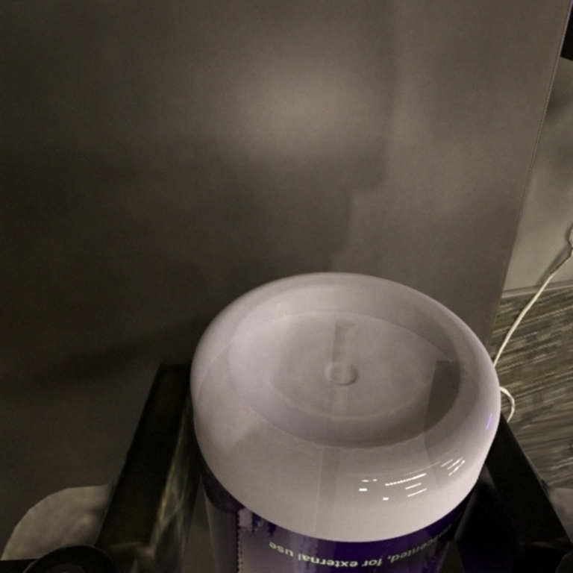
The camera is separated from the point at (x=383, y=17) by 4 in.
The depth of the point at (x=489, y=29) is 4 in.
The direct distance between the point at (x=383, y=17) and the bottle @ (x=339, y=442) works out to 3 in.
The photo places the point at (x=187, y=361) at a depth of 4 in.
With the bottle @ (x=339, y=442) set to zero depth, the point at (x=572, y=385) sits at 62 in.
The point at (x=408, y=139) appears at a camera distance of 5 in.
